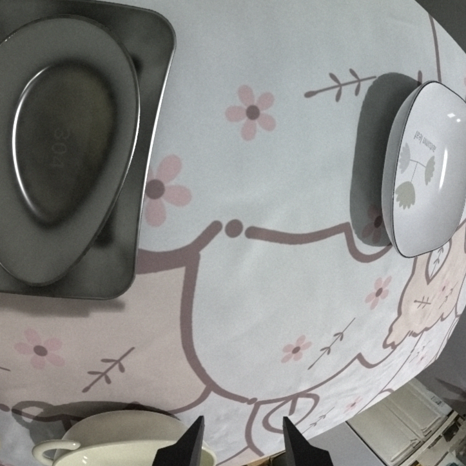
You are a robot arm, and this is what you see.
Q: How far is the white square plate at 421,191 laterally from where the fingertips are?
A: In the left-right direction, the white square plate is displaced from the claw by 20.7 centimetres to the right.
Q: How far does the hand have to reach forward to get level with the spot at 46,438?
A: In the pointing direction, the distance still to close between the jaws and the spot at 46,438 is 8.2 centimetres.
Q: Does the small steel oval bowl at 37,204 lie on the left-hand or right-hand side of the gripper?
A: In this image, the small steel oval bowl at 37,204 sits on the gripper's left.
